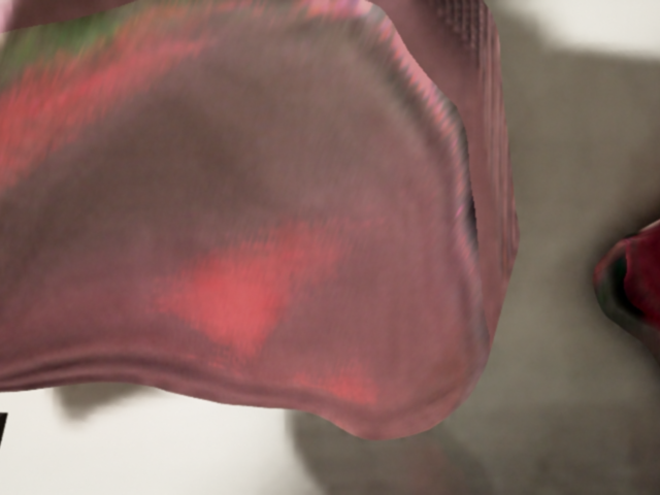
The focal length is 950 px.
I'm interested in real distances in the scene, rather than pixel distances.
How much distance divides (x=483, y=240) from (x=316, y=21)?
0.04 metres

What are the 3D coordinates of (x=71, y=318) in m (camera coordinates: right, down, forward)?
(-0.039, 0.011, 0.145)

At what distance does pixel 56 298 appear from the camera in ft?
0.47

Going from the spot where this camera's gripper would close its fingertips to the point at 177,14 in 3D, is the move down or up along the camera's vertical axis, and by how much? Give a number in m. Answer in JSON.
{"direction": "up", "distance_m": 0.021}

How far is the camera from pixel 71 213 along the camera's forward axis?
0.14 meters

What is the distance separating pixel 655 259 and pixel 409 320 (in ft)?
0.32

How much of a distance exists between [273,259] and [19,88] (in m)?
0.05

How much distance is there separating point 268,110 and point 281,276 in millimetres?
25

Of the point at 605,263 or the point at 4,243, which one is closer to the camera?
the point at 4,243

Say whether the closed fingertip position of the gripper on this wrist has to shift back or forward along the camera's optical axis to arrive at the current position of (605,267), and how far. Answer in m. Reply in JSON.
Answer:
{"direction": "forward", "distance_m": 0.040}

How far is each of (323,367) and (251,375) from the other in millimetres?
11

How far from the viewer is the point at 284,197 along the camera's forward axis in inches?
5.52

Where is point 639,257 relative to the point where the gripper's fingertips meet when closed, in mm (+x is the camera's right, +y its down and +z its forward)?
(141, 17, 27)

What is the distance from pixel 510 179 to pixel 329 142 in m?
0.03

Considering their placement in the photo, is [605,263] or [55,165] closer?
[55,165]

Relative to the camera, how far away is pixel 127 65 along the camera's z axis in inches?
5.66

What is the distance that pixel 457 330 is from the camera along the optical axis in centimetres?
14.1

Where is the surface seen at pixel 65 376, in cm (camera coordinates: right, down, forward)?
(-4.1, 2.0, 14.9)

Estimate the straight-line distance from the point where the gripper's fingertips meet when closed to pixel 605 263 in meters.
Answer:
0.14

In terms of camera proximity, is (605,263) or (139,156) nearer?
(139,156)

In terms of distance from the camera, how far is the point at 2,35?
15.2 centimetres

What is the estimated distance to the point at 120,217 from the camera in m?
0.14

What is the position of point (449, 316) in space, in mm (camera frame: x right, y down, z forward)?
(18, 10, 141)

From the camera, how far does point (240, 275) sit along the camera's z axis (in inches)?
5.56

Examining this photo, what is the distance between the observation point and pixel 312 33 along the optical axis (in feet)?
0.47
